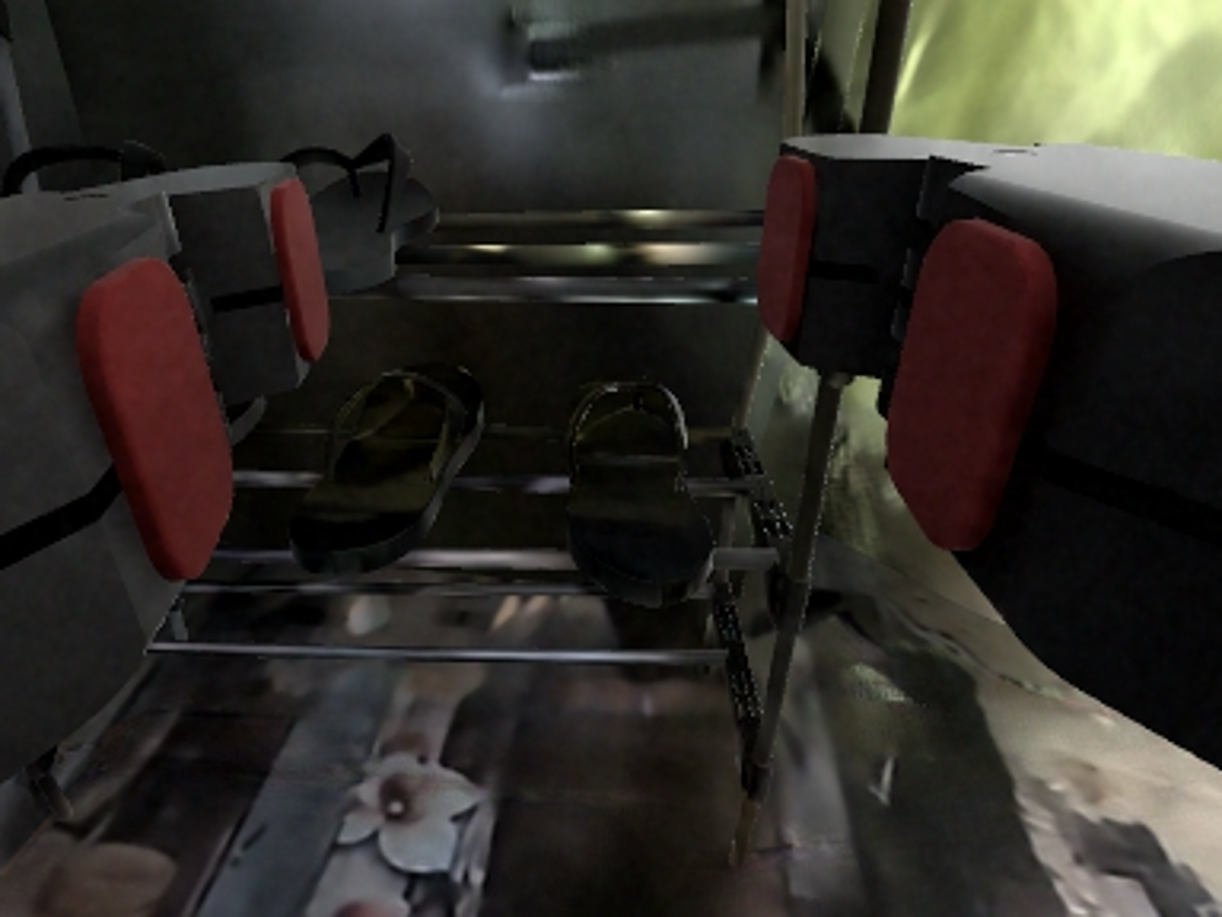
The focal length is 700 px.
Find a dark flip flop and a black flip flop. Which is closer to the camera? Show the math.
Dark flip flop: pixel (415, 405), depth ~ 58.2 cm
Black flip flop: pixel (622, 552), depth ~ 39.7 cm
Depths: 39.7 < 58.2
Answer: black flip flop
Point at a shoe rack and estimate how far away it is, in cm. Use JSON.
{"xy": [793, 558], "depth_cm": 40.5}
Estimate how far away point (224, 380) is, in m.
0.130
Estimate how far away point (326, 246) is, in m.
0.371
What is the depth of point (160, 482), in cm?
7.3
